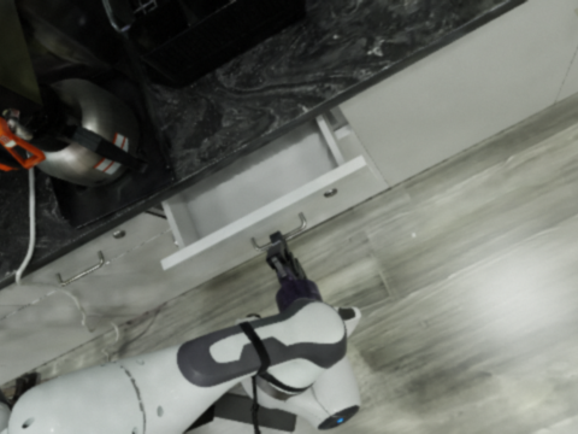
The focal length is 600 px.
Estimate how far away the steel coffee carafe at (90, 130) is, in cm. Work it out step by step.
Real size: about 15.8 cm
Edges: (76, 183), (102, 89)
Apparent size = sqrt((102 - 76)^2 + (183 - 89)^2) = 98 px
Depth = focal length * real size / apparent size = 600 * 15.8 / 98 = 96.7 cm
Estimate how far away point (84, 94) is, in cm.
94.1
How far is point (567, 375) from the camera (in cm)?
154.8
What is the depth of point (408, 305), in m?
1.686
